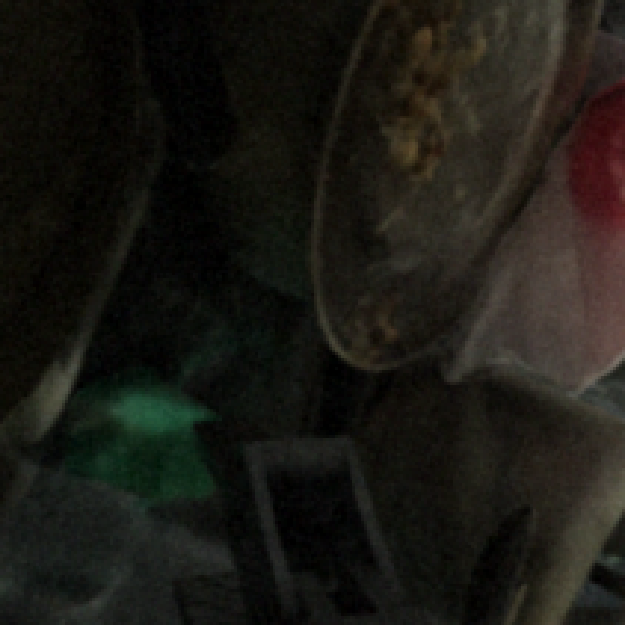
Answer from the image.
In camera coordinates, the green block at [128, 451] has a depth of 35.8 cm.
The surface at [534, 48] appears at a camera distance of 42.9 cm.
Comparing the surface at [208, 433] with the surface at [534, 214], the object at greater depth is the surface at [534, 214].
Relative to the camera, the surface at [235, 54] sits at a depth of 34.9 cm.
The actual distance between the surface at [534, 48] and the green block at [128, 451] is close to 24.0 cm.
